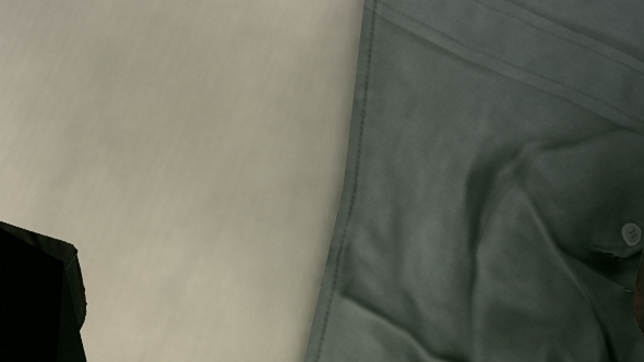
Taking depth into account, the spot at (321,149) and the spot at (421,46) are 61 mm apart.
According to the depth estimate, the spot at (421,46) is 297 mm from the camera.
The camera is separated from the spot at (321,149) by 292 mm.
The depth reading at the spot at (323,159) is 292 mm.
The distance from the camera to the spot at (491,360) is 269 mm.
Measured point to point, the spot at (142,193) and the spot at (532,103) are 161 mm apart.
